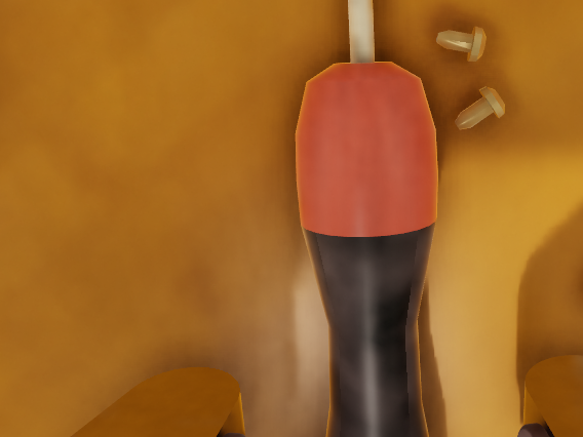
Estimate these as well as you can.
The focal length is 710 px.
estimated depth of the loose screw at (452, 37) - 12.8 cm.
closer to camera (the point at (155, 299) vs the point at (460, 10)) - The point at (460, 10).
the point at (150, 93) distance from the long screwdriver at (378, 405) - 7.5 cm.
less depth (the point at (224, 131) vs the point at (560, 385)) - The point at (560, 385).
